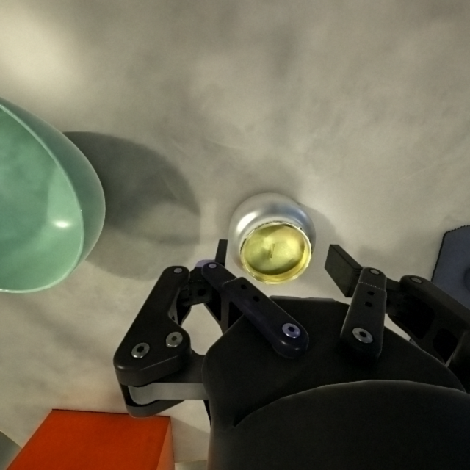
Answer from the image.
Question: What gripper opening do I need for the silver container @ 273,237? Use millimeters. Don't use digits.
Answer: Seventy-nine millimetres

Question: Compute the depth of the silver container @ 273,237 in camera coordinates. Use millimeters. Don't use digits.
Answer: One hundred seventy-three millimetres

